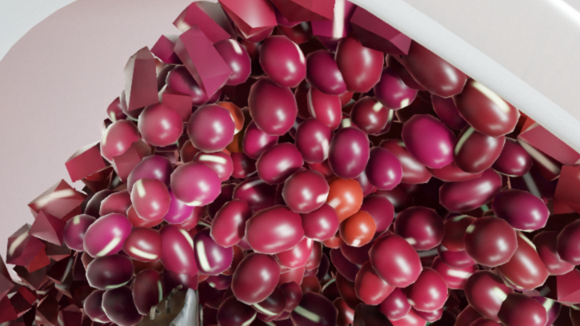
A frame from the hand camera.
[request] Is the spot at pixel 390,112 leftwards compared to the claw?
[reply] Nope
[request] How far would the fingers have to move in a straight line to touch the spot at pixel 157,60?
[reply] 4.6 cm
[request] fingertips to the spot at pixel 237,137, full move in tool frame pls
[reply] Left: 0.5 cm; up: 3.1 cm; forward: 0.7 cm
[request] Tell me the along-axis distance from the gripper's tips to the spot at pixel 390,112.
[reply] 1.0 cm
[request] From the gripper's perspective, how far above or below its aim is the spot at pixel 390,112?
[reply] Up: 3.5 cm
